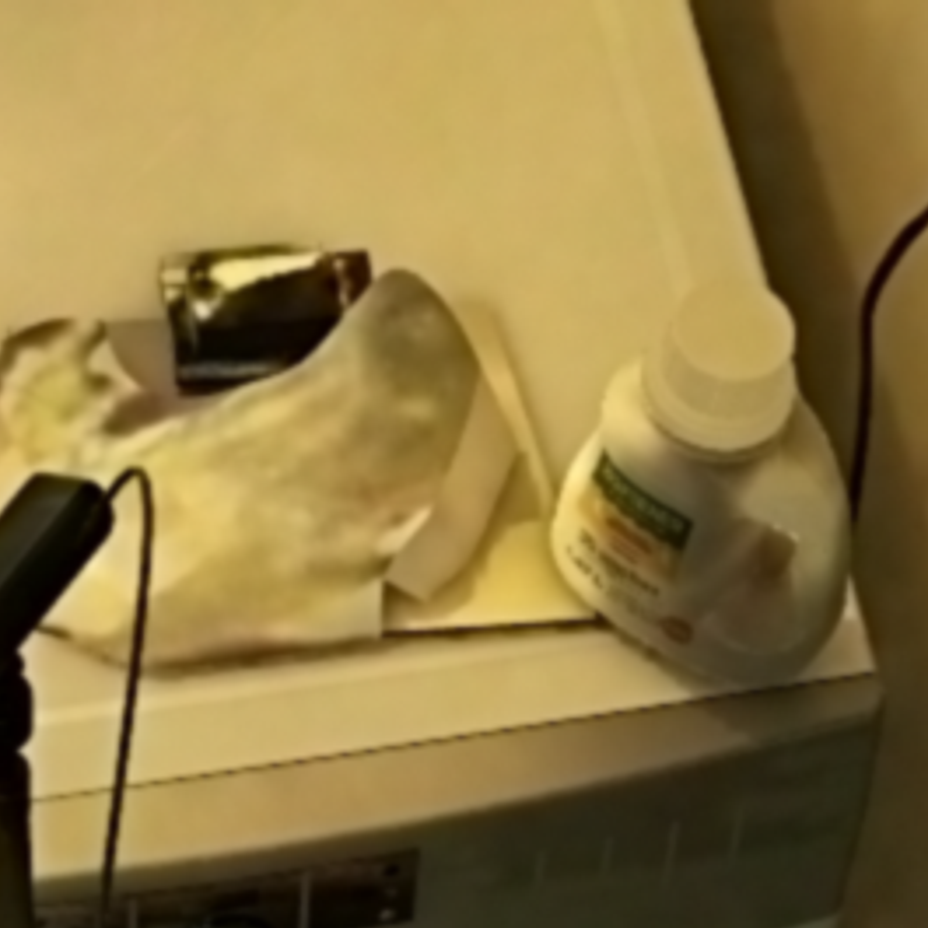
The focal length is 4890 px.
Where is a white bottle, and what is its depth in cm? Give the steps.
Position in the image: (695, 537)
Opposite edges: (567, 478), (850, 564)
Span in pixels = √((850 − 567)² + (564 − 478)²) = 296 px
Actual span ≈ 14.6 cm
Distance from the camera = focal length × actual span ÷ span in pixels = 4890 × 14.6 ÷ 296 = 241.2 cm
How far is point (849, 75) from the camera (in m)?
2.715
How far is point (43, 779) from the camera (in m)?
2.381
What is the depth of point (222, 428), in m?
2.424
